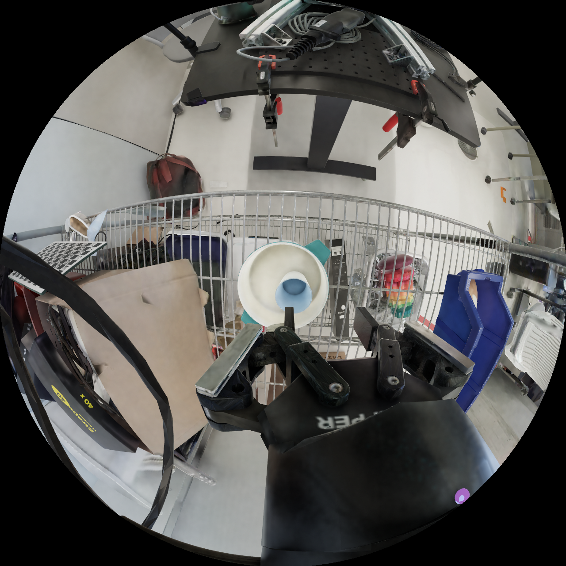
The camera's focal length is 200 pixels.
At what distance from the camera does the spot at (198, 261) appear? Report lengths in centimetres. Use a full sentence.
From the viewpoint of this photo, the spot at (198, 261) is 71.4 centimetres away.
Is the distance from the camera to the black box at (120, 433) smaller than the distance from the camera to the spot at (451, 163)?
yes
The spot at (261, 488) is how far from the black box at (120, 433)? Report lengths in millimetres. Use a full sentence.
The estimated distance from the spot at (261, 488) to the black box at (120, 433) is 825 millimetres.
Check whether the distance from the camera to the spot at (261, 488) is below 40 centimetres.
no
